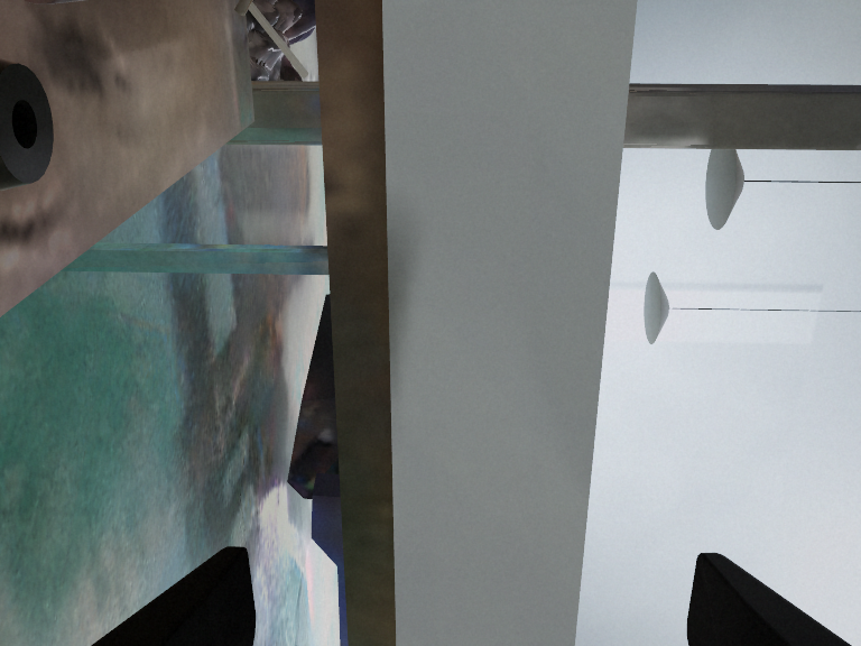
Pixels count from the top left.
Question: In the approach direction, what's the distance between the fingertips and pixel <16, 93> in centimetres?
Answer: 22.0

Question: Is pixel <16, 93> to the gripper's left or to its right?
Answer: left

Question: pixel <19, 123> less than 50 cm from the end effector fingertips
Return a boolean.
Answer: True

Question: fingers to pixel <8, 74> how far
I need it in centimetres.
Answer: 27.5

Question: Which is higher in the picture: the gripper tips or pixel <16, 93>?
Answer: Pixel <16, 93>

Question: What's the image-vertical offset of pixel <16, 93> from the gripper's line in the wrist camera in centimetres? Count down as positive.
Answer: -2.9

